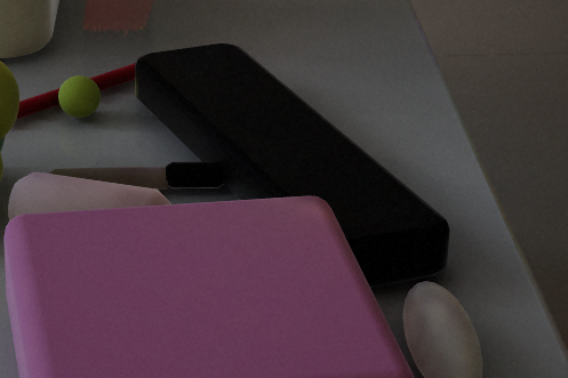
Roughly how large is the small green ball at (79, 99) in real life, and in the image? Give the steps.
True size ≈ 1.4 cm
Opposite edges: (79, 75), (79, 117)
Size in the image = 117 − 75 = 42 px
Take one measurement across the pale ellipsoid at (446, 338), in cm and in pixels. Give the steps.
True size ≈ 1.8 cm
Opposite edges: (412, 356), (472, 326)
Size in the image = √((472 − 412)² + (356 − 326)²) = 67 px
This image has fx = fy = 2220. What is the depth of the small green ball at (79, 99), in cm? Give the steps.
Depth = focal length × true size ÷ size in the image = 2220 × 1.4 ÷ 42 = 74.0 cm
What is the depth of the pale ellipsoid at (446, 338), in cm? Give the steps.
Depth = focal length × true size ÷ size in the image = 2220 × 1.8 ÷ 67 = 59.6 cm
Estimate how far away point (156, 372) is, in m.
0.515
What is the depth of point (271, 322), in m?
0.538
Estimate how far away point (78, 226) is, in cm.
58.8
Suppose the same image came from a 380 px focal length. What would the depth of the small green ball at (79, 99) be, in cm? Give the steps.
Depth = focal length × true size ÷ size in the image = 380 × 1.4 ÷ 42 = 12.7 cm
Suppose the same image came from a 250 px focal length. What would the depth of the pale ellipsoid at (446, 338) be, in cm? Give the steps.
Depth = focal length × true size ÷ size in the image = 250 × 1.8 ÷ 67 = 6.7 cm
